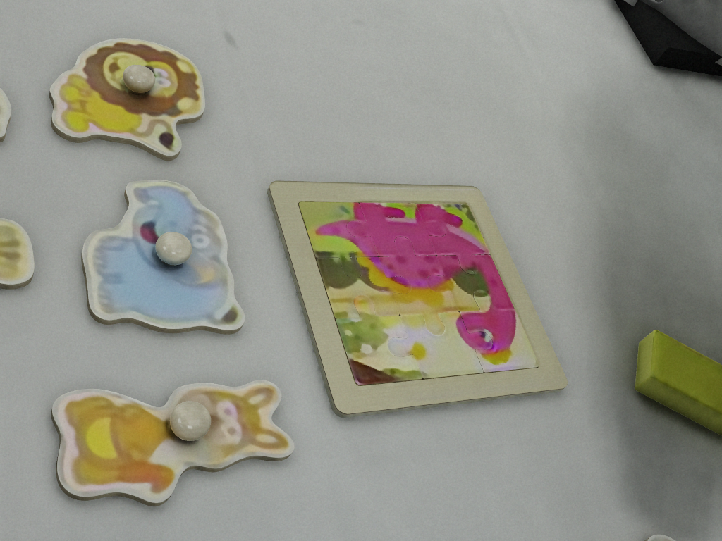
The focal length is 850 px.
pixel (5, 324) depth from viewpoint (centimetres): 28.2
range to the wooden dinosaur puzzle board seen at (382, 396) (centimetres): 31.9
pixel (447, 25) distance from lens (centimetres): 49.4
pixel (631, 365) observed depth (centimetres): 38.8
depth at pixel (125, 17) (centimetres): 39.2
pixel (496, 362) camera range (centimetres): 35.1
